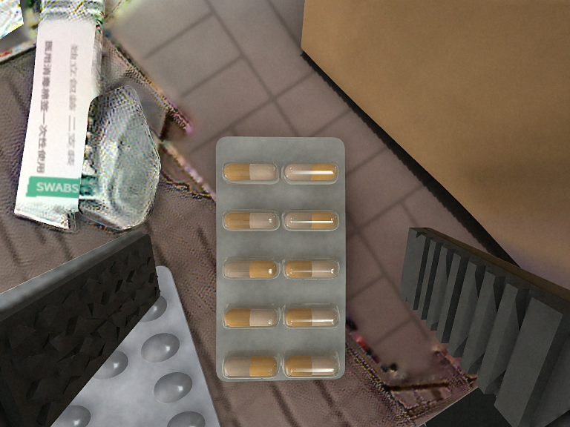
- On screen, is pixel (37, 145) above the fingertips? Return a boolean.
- True.
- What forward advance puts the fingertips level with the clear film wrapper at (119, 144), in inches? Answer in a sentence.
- The along-axis distance from the fingertips to the clear film wrapper at (119, 144) works out to 1.2 inches.
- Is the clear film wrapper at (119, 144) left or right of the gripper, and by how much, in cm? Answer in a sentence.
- The horizontal offset in the image from the tool tip to the clear film wrapper at (119, 144) is 6.7 centimeters left.
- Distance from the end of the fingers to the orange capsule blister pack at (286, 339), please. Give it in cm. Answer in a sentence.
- From the fingertips, the distance to the orange capsule blister pack at (286, 339) comes to 4.4 centimeters.
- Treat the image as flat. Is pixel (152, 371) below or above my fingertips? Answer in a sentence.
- In the image, pixel (152, 371) is below the fingertips.
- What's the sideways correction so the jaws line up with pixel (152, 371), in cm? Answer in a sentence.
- The left/right gap between the gripper fingers and pixel (152, 371) measures 5.5 centimeters left.
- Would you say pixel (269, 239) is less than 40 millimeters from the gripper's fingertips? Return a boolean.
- True
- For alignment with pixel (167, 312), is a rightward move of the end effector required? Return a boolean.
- False
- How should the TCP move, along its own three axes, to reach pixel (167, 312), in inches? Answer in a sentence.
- Move the gripper 1.9 inches left, 1.2 inches down and 0.6 inches forward.
